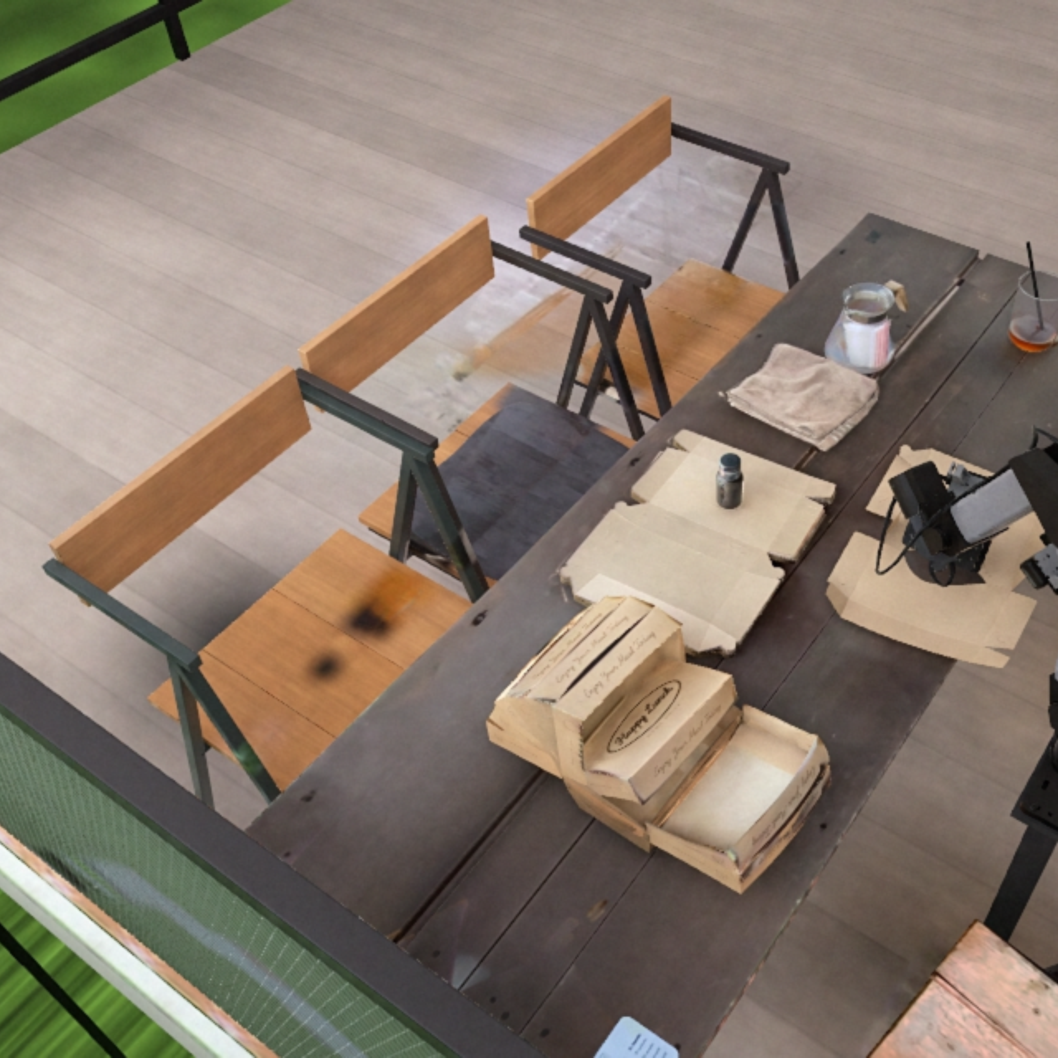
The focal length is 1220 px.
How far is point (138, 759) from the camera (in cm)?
113.8
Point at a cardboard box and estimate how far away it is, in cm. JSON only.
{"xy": [667, 757], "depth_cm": 138.9}
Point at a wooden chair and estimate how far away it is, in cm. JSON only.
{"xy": [999, 1012], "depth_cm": 156.6}
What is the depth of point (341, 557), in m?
2.113
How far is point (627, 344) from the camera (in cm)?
248.5
